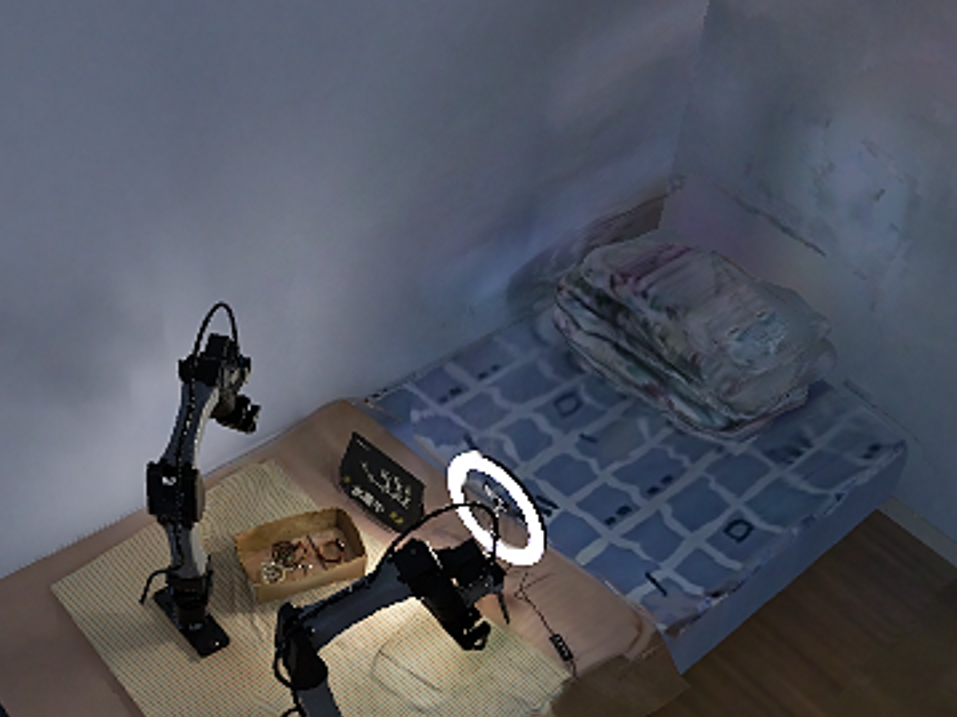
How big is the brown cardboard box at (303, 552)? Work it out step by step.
Actual size ≈ 26.1 cm
Endpoints: (243, 569), (362, 536)
Size in the image = √((362 - 243)² + (569 - 536)²) = 123 px
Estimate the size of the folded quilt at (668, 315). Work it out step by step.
Actual size ≈ 67.6 cm
Endpoints: (583, 260), (804, 402)
Size in the image = √((804 - 583)² + (402 - 260)²) = 263 px
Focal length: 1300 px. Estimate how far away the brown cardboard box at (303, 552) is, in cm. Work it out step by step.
Distance from the camera = focal length · actual size / size in the image = 1300 · 26.1 / 123 = 275.9 cm
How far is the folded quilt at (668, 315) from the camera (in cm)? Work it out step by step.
Distance from the camera = focal length · actual size / size in the image = 1300 · 67.6 / 263 = 334.1 cm
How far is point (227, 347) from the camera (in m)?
2.536
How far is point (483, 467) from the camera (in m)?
2.466
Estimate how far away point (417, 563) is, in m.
2.127
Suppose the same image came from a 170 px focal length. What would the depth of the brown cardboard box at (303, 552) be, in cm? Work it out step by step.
Distance from the camera = focal length · actual size / size in the image = 170 · 26.1 / 123 = 36.1 cm
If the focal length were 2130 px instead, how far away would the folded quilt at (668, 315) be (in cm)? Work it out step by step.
Distance from the camera = focal length · actual size / size in the image = 2130 · 67.6 / 263 = 547.5 cm
